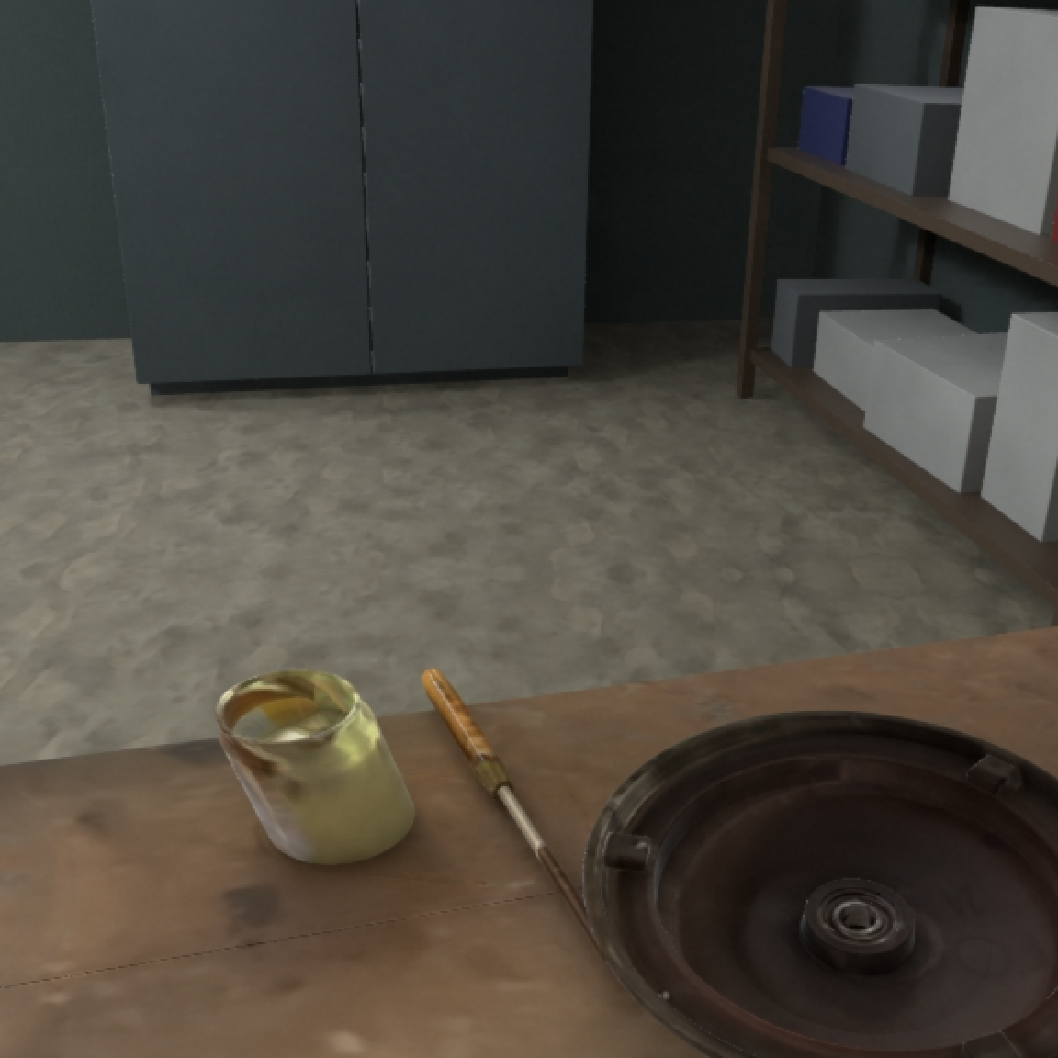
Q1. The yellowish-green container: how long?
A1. 9.5 cm

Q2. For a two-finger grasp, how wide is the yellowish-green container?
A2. 6.1 cm

